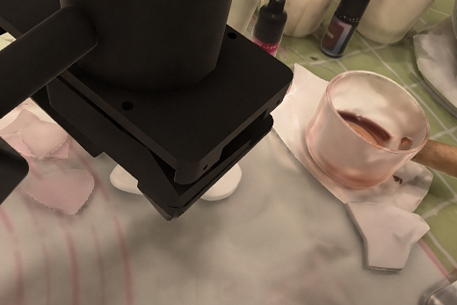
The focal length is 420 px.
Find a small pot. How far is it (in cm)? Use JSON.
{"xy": [369, 128], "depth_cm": 29.0}
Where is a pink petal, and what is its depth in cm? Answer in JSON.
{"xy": [57, 192], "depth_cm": 22.8}
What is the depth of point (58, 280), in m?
0.20
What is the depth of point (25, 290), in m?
0.20
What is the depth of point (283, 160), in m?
0.27
